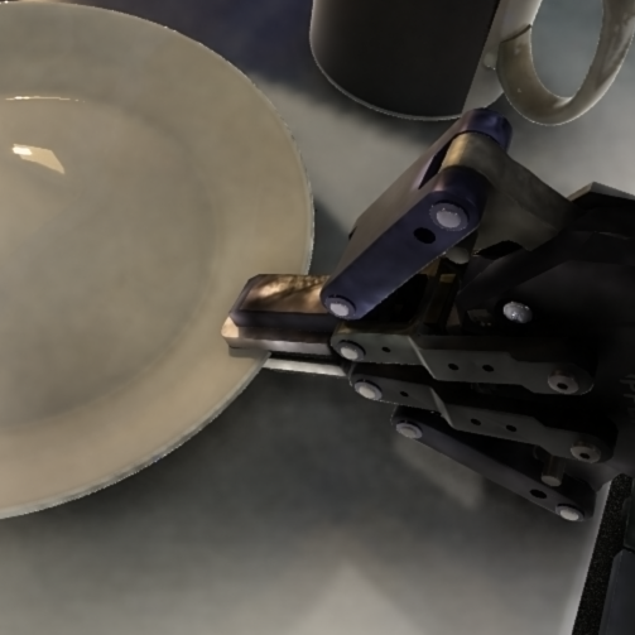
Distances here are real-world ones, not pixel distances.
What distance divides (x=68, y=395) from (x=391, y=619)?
0.107 m

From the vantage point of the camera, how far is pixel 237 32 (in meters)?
0.350

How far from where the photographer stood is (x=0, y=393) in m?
0.245

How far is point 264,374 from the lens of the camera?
267mm

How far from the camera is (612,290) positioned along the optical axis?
0.166m

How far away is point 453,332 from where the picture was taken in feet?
0.657

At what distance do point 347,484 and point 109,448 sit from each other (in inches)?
2.68

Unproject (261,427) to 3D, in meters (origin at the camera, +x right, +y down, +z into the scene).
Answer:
(-0.016, 0.032, 0.258)

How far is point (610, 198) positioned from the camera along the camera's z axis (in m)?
0.169

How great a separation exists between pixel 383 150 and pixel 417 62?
0.118ft

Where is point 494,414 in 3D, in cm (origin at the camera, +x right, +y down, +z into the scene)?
(4.2, 2.2, 20.6)

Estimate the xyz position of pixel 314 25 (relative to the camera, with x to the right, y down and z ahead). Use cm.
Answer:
(-0.1, -11.6, 33.1)

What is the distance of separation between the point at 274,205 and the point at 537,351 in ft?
0.389

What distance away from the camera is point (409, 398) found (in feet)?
0.737

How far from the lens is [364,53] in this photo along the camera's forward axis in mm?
310

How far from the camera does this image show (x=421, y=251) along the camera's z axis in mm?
176

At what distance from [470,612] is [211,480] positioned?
78 millimetres

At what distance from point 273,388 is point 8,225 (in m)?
0.098
